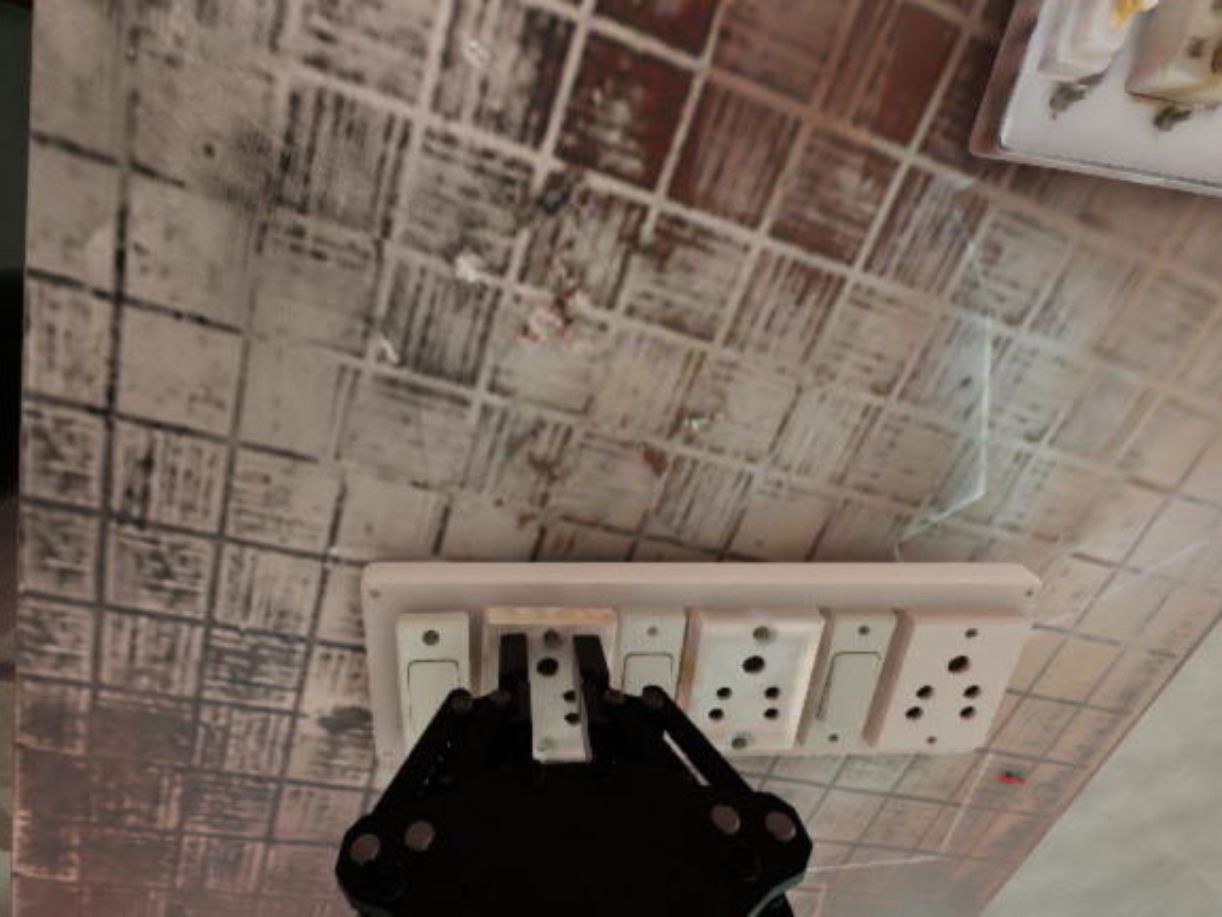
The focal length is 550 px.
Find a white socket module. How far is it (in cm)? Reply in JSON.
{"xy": [730, 697], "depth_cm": 19.0}
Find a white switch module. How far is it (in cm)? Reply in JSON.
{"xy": [841, 703], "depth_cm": 19.2}
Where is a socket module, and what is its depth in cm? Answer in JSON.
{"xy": [968, 682], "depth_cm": 19.2}
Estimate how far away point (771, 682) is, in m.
0.189
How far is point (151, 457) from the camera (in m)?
0.166
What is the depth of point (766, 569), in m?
0.188
